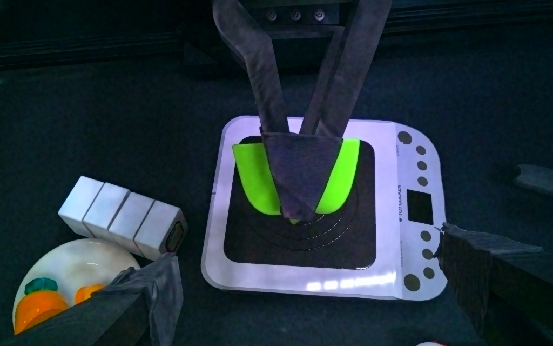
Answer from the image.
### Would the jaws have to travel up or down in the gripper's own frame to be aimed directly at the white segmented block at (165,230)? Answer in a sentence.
To aim directly at the white segmented block at (165,230), the end effector must shift, in its own frame, down.

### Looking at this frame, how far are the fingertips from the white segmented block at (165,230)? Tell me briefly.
0.267 metres from the fingertips.

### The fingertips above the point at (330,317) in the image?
Yes.

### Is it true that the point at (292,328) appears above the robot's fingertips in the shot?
No.

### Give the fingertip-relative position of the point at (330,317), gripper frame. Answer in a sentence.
Go 0.037 metres right, 0.194 metres down and 0.176 metres forward.

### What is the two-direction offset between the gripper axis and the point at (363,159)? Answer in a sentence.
To line the gripper up with the point at (363,159) in its own frame, it should move 0.069 metres right and 0.103 metres down.

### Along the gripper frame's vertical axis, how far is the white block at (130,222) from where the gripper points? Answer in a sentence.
The up/down move of the end effector in its own frame that lines it up with the white block at (130,222) is 0.135 metres down.

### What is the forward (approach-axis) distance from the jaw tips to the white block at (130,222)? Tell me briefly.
Estimated 0.220 metres.

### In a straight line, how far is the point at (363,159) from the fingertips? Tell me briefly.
Close to 0.285 metres.

